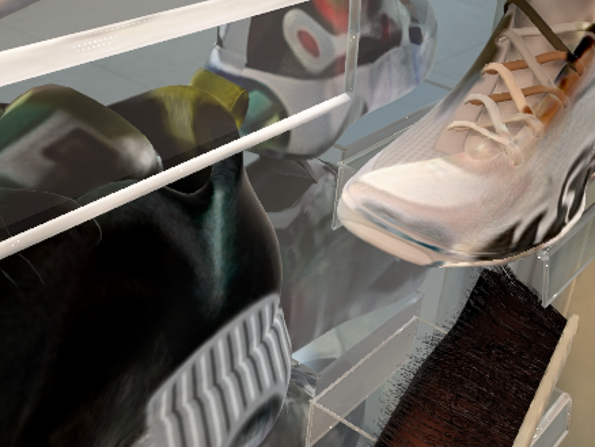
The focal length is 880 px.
Q: At what distance from the camera does the brush at 454,400 appear? Reply in plain English.
A: Roughly 50.4 centimetres.
Q: How distant is the spot at pixel 484,71 from the brush at 454,400? Reply in plain English.
A: About 18.9 centimetres, straight-line.
Q: Checking: how far is the spot at pixel 254,425 from my camera right now? Reply in plain English.
A: Its depth is about 26.3 centimetres.
